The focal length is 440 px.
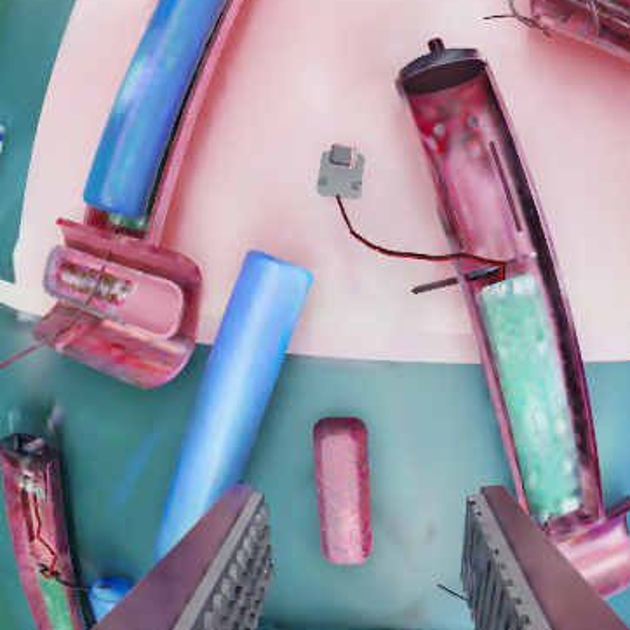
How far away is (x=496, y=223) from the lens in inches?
5.72

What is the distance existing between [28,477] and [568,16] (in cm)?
32.4

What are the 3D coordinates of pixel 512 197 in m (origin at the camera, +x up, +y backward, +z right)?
(0.040, -0.136, 0.068)

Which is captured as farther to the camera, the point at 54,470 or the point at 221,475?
the point at 54,470

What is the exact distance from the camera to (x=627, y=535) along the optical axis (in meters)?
0.15

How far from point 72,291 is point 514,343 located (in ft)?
0.57

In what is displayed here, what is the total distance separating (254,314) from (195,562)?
0.292 feet

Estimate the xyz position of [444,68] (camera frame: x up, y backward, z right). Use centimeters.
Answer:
(8.1, -12.3, 4.2)

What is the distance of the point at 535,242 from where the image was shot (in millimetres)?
137

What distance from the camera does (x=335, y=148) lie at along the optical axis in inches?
5.87

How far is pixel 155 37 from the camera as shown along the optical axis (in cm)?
12.3

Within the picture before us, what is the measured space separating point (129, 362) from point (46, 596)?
0.18 meters

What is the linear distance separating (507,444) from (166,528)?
0.13 metres

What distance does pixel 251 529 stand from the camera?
7.1cm

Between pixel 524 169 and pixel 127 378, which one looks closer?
pixel 524 169

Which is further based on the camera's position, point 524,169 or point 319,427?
point 319,427

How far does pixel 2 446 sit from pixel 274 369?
14.2cm

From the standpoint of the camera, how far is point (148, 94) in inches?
5.01

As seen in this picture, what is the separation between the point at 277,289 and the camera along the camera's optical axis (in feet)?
0.45

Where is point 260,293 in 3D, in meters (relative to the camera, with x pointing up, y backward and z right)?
(0.007, -0.137, -0.017)

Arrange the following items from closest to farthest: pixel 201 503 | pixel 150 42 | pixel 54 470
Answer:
pixel 150 42
pixel 201 503
pixel 54 470

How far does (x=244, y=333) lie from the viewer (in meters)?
0.14

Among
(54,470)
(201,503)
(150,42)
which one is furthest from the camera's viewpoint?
(54,470)
